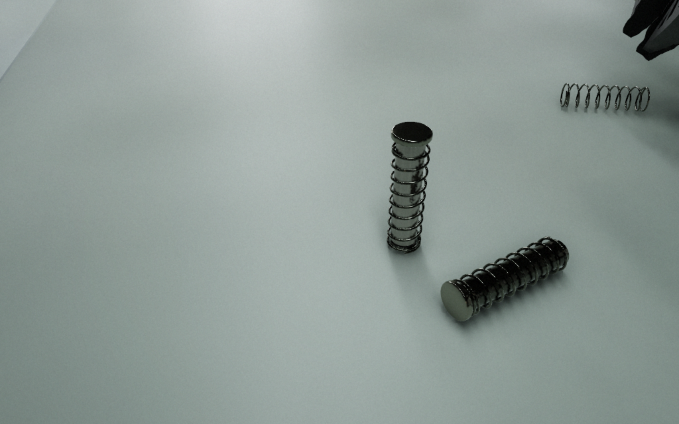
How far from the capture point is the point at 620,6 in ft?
1.677

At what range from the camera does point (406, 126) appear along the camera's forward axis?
8.29 inches

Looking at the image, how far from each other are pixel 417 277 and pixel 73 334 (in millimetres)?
139

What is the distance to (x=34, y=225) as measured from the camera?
0.259 m

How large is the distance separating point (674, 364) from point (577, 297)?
0.040 metres

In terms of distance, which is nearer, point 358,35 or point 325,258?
point 325,258

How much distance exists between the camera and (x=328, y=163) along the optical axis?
0.300m

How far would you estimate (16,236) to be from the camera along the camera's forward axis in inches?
9.95

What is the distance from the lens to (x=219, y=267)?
23.4 cm

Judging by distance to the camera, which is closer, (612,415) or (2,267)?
(612,415)

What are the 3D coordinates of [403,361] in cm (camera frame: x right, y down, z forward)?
(2.3, 5.5, 19.4)

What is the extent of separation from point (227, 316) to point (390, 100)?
0.674ft

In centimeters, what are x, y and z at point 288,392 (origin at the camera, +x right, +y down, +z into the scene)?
(-1.8, 6.3, 18.4)

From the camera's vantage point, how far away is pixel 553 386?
18.5 cm

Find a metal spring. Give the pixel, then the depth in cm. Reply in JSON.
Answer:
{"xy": [412, 250], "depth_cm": 23.9}

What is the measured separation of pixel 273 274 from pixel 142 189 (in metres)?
0.100

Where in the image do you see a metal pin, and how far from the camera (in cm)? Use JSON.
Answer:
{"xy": [453, 305], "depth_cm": 20.5}

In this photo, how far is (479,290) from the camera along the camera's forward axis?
203 mm

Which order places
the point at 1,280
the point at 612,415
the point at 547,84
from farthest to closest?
the point at 547,84 → the point at 1,280 → the point at 612,415
